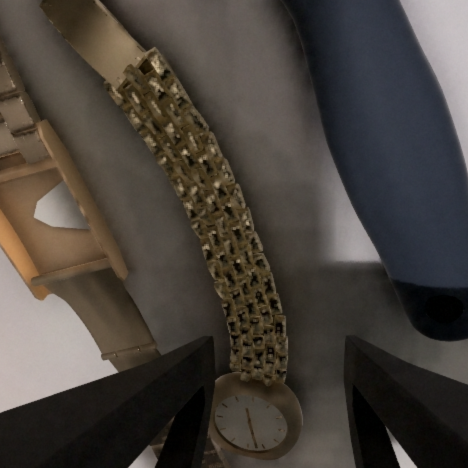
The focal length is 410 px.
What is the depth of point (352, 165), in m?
0.082
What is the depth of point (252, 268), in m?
0.107
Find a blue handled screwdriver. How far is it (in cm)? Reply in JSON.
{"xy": [380, 118], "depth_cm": 7.3}
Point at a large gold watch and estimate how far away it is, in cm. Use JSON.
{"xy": [14, 167], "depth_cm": 9.6}
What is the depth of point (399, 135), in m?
0.074
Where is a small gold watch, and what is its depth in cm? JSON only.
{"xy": [164, 120], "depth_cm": 9.0}
